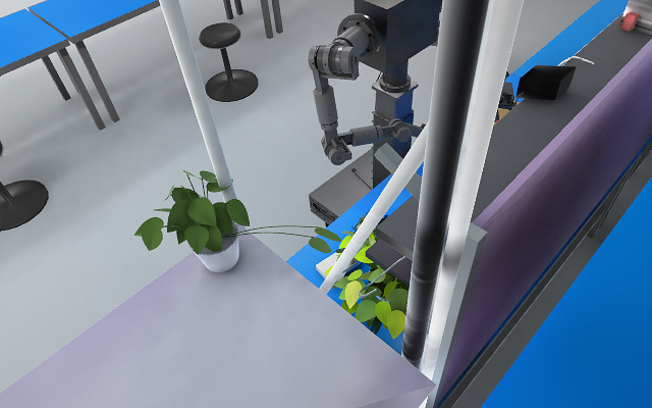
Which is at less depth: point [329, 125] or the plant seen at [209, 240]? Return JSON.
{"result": "plant seen at [209, 240]"}

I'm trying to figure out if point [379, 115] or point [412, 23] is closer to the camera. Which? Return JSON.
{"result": "point [412, 23]"}

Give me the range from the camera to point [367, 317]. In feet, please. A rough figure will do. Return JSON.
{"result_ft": 5}

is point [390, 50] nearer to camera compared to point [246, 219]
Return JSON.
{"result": false}

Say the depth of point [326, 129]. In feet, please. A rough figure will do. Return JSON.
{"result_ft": 6}

